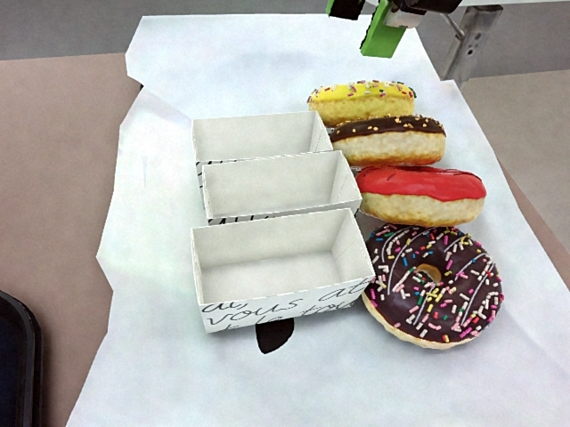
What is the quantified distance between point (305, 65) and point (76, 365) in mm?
357

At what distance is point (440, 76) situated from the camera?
1009mm

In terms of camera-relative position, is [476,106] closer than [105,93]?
No

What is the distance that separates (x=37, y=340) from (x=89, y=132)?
0.221 m

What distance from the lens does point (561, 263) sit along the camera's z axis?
32.5cm

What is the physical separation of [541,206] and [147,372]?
172.9 cm

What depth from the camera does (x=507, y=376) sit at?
0.786 feet

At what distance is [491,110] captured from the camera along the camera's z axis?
6.231ft

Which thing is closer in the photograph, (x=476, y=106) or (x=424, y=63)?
(x=424, y=63)

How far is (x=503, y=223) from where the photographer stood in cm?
30.7

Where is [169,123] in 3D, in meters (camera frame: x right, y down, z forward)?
(-0.113, -0.089, 0.374)

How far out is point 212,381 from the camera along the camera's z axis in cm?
24.1

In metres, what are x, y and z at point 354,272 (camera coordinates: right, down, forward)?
(0.048, 0.041, 0.263)

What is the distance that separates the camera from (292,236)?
27.4 cm

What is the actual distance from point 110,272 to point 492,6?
96.2cm

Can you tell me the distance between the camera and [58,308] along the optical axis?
27.9cm

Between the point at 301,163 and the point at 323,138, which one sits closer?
the point at 301,163
